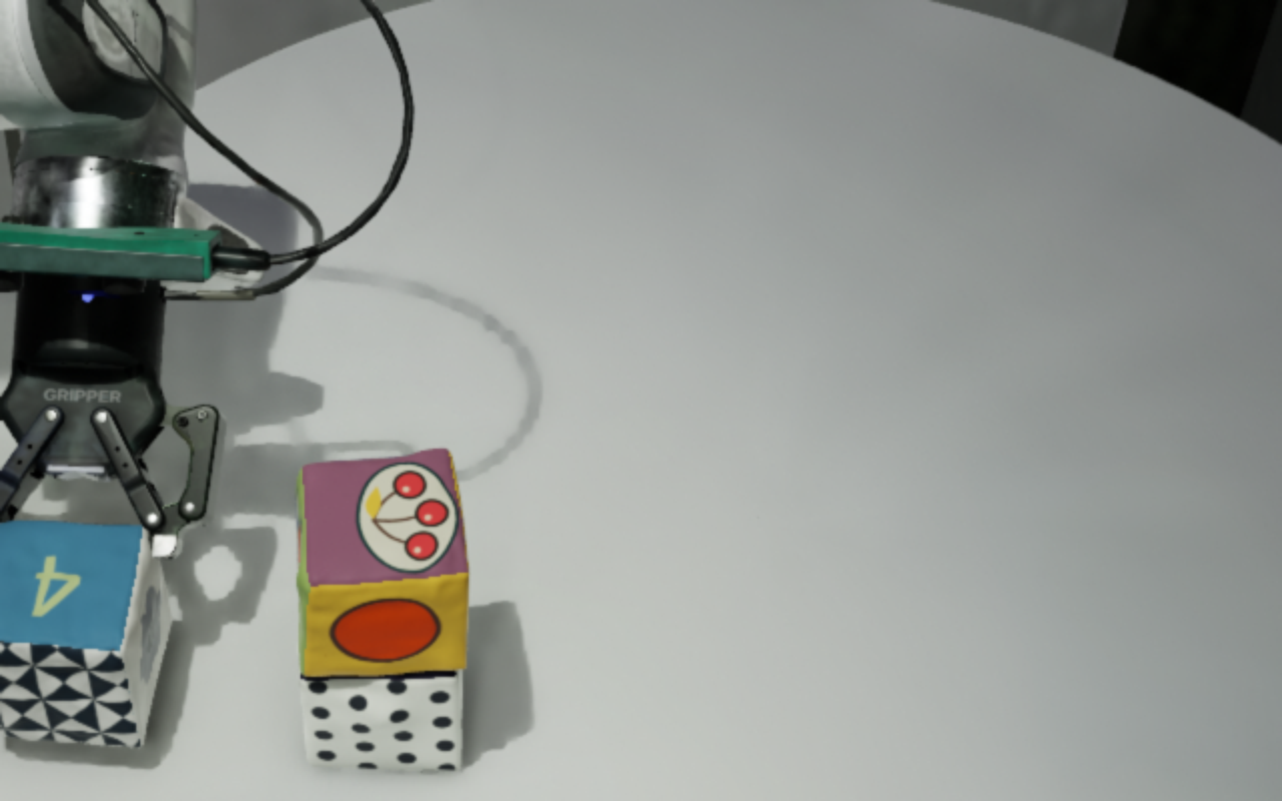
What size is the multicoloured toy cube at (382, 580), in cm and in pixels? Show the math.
Physical span ≈ 10.5 cm
Edge pixels: (379, 458), (385, 674)
Span in the image = sqrt((385 - 379)^2 + (674 - 458)^2) = 216 px
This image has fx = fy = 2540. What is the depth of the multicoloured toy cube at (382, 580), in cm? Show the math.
Distance = focal length * physical span / span in the image = 2540 * 10.5 / 216 = 123.5 cm
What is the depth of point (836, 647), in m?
1.370
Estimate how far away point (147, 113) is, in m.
1.261
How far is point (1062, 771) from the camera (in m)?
1.325
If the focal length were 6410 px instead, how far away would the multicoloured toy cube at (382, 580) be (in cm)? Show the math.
Distance = focal length * physical span / span in the image = 6410 * 10.5 / 216 = 311.6 cm
